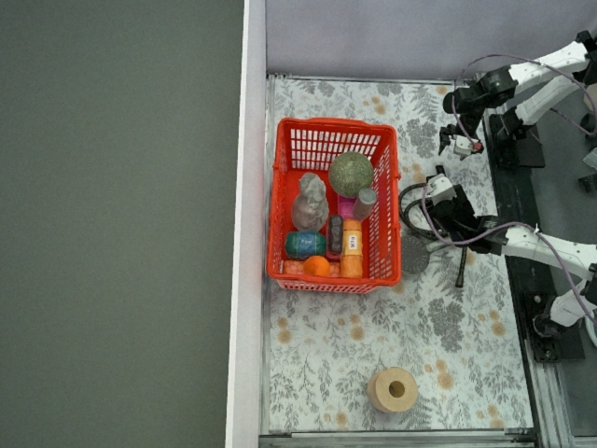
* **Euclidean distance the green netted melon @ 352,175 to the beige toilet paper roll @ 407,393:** 2 feet
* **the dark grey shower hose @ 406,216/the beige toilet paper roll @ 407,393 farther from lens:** the dark grey shower hose
